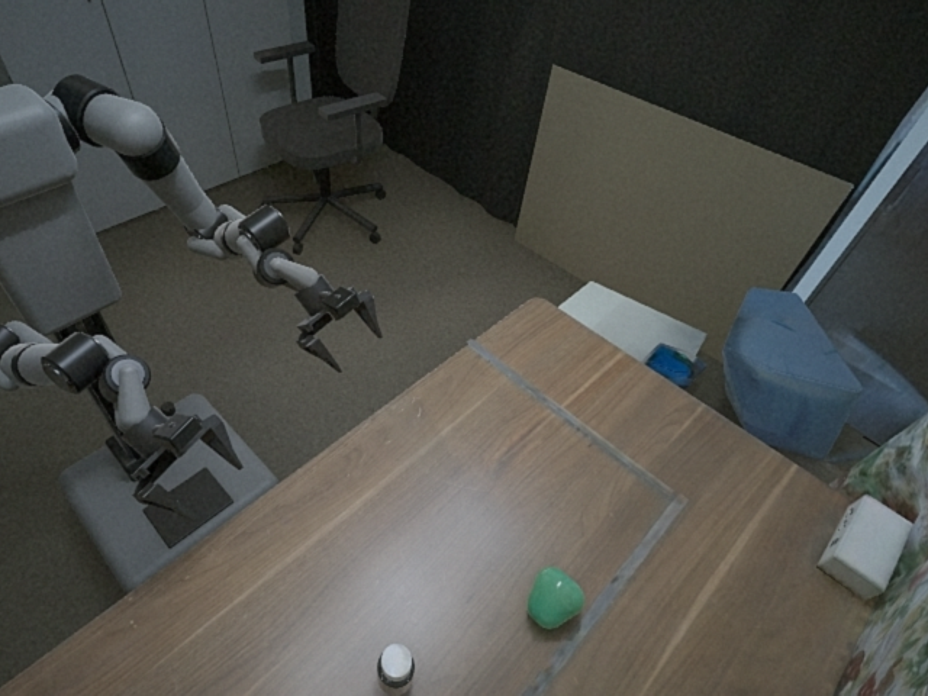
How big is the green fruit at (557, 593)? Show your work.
True span ≈ 7.1 cm
Opposite edges: (533, 617), (571, 580)
Span in the image = √((571 − 533)² + (617 − 580)²) = 53 px
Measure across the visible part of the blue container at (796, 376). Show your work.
True span ≈ 41.4 cm
Opposite edges: (726, 338), (853, 408)
Span in the image = √((853 − 726)² + (408 − 338)²) = 145 px
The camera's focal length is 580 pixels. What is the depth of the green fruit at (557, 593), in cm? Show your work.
Depth = focal length × true span / span in the image = 580 × 7.1 / 53 = 77.7 cm
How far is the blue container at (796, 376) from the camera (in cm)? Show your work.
Depth = focal length × true span / span in the image = 580 × 41.4 / 145 = 165.6 cm
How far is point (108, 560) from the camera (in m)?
1.514
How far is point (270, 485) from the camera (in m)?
1.664
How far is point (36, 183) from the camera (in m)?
0.876
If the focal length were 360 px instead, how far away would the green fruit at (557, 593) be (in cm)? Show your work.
Depth = focal length × true span / span in the image = 360 × 7.1 / 53 = 48.2 cm
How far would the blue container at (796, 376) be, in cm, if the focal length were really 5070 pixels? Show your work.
Depth = focal length × true span / span in the image = 5070 × 41.4 / 145 = 1447.6 cm
